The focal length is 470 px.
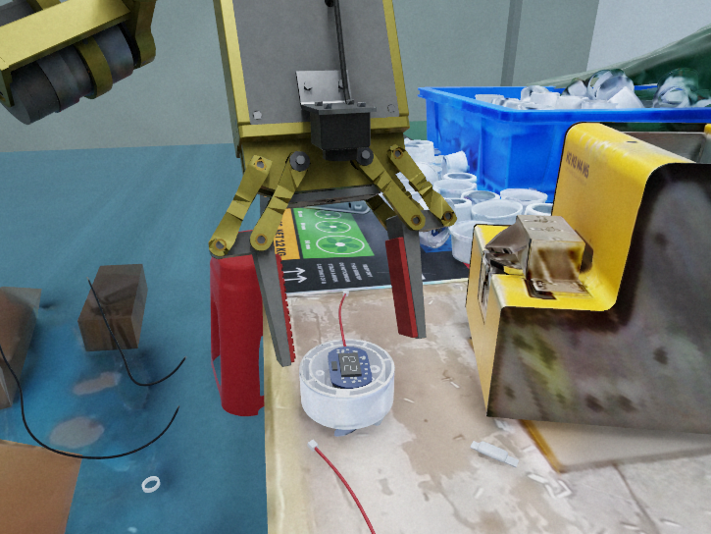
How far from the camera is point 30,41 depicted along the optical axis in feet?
1.270

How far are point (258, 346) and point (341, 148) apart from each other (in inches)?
42.88

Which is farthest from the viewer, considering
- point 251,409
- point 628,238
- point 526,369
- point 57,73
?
point 251,409

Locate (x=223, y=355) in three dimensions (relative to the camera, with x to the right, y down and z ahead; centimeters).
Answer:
(-35.6, 23.8, 126.3)

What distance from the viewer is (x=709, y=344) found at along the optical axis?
8.97 inches

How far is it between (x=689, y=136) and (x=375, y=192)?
206 mm

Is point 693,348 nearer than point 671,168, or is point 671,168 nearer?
point 671,168

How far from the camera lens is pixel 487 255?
0.915 feet

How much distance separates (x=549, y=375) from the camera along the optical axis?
245mm

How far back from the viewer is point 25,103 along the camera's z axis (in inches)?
16.05

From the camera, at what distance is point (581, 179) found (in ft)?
0.914

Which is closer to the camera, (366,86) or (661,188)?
(661,188)

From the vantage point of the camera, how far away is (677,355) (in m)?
0.232

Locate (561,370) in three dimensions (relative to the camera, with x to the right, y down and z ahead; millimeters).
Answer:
(106, 53, 243)

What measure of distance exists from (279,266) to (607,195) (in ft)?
0.561

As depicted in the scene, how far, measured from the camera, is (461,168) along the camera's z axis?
2.254 feet

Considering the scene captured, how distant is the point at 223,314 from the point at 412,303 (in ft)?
3.398
